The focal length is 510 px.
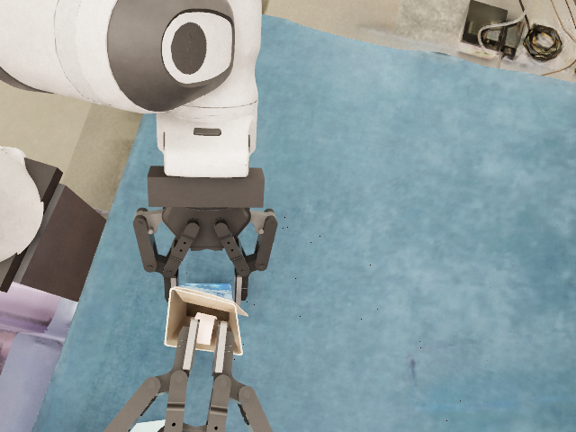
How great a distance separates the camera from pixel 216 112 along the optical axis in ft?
1.330

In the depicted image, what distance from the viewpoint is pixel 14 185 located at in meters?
0.612

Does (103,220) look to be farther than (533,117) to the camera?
Yes

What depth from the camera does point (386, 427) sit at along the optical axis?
23.69 inches

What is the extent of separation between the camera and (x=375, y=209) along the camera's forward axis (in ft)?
2.227

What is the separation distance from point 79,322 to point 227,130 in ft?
1.213

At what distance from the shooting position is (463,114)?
2.367 ft

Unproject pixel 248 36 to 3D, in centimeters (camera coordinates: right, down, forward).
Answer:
(-3.1, -14.1, 39.6)

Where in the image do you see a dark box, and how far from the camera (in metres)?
(470, 22), 1.566 metres

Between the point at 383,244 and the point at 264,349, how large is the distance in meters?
0.205

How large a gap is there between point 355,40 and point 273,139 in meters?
0.203

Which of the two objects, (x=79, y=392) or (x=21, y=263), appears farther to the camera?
(x=21, y=263)

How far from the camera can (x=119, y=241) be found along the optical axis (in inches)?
25.95

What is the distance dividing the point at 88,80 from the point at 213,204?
0.131m

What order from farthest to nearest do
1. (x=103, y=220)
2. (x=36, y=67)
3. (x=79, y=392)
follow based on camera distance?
(x=103, y=220) → (x=79, y=392) → (x=36, y=67)

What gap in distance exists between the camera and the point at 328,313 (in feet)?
2.094

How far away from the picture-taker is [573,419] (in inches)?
23.94

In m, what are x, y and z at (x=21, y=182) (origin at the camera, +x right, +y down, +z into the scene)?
(-0.332, -0.042, 0.630)
